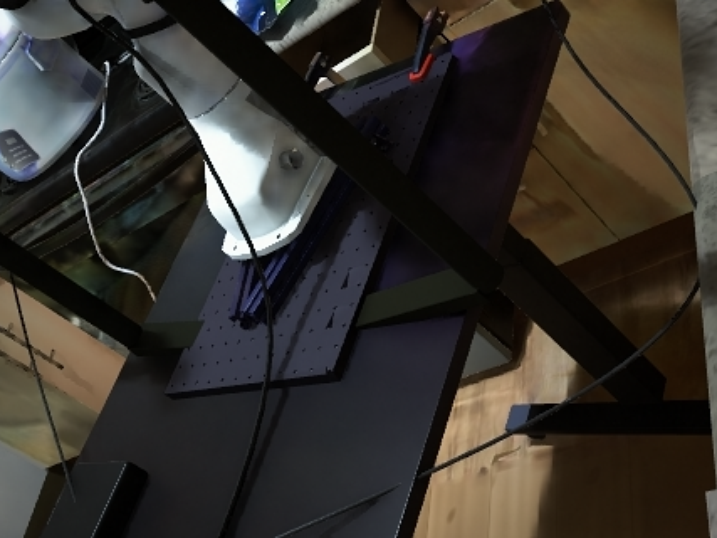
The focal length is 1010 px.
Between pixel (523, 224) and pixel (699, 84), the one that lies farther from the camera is pixel (523, 224).
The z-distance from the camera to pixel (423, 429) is 0.89 metres.
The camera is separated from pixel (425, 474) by 0.87 metres.
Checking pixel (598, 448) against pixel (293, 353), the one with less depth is pixel (293, 353).
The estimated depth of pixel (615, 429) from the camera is 1.77 metres.
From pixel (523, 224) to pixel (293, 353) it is 0.97 metres.
